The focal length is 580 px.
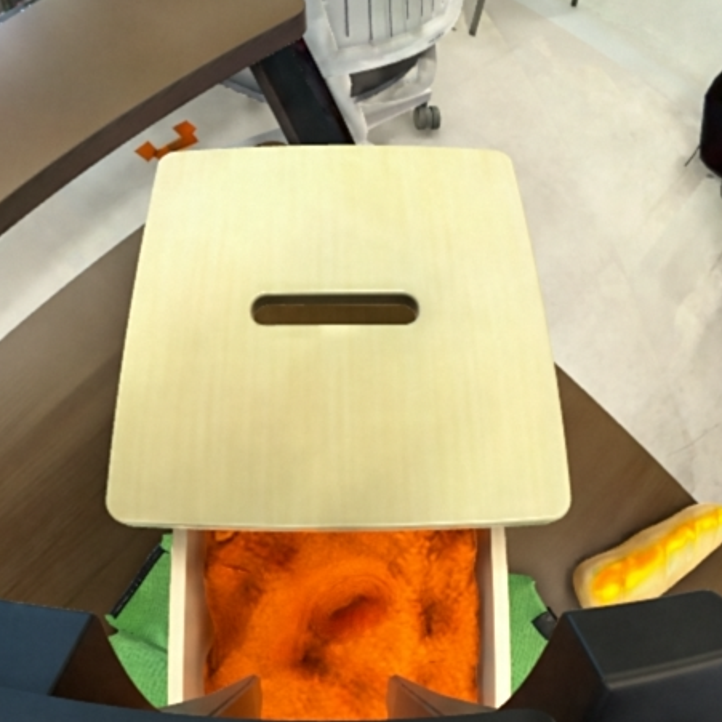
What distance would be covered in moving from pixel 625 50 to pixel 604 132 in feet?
1.56

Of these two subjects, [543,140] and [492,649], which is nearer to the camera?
[492,649]

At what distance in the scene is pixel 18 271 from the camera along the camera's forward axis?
3.675 feet

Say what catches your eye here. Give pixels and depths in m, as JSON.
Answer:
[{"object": "bread roll", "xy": [665, 565], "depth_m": 0.249}, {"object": "wooden box", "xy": [375, 338], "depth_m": 0.193}, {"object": "light chair", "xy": [373, 13], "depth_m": 0.675}]

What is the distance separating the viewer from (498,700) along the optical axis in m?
0.16

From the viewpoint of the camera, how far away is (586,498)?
0.29 meters

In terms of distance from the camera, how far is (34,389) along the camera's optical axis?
29.3 centimetres

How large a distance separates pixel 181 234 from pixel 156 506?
101 mm

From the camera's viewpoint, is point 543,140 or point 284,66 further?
point 543,140

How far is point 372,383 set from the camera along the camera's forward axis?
18.7 centimetres

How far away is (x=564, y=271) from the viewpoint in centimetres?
119.4

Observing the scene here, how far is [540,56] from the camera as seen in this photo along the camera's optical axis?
1.50 metres

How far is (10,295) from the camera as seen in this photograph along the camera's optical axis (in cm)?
109.6

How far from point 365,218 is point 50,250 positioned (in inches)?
46.27

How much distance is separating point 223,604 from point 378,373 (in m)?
0.10

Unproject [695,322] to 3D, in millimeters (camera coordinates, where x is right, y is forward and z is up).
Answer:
(763, 1171, 89)

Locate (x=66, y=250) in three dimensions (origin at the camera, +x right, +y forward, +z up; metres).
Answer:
(-0.644, 1.146, 0.248)

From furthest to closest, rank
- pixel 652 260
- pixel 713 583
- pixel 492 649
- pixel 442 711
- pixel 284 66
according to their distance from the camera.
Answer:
pixel 652 260, pixel 284 66, pixel 713 583, pixel 492 649, pixel 442 711
